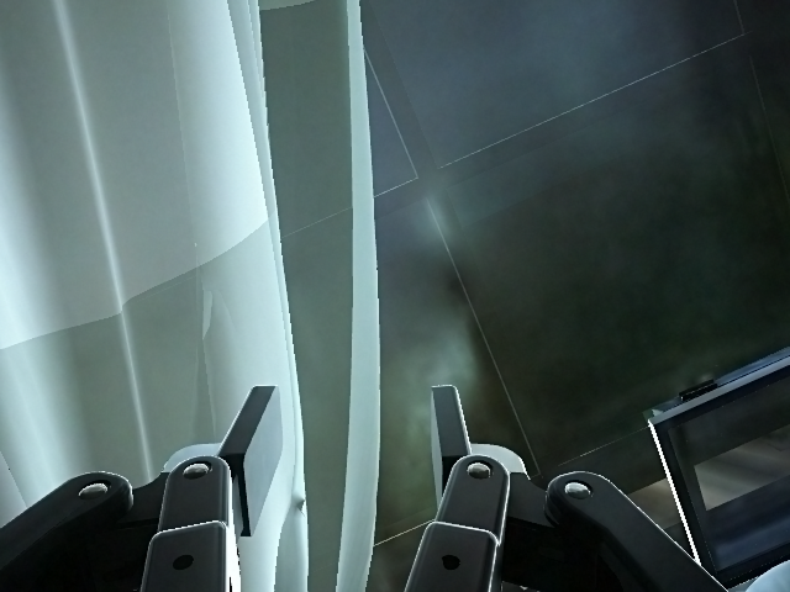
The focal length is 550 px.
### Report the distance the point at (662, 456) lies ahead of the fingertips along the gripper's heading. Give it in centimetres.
23.6 cm

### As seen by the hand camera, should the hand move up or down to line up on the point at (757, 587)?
down

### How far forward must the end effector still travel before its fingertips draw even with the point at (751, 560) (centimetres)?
21.0 cm

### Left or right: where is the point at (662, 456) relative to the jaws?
right

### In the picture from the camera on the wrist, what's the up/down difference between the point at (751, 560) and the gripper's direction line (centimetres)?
25.7 cm down

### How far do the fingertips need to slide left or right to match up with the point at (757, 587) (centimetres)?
26.3 cm right

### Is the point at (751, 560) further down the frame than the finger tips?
yes

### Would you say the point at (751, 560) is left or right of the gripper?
right

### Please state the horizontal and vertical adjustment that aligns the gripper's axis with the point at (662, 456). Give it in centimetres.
22.4 cm right, 17.8 cm down

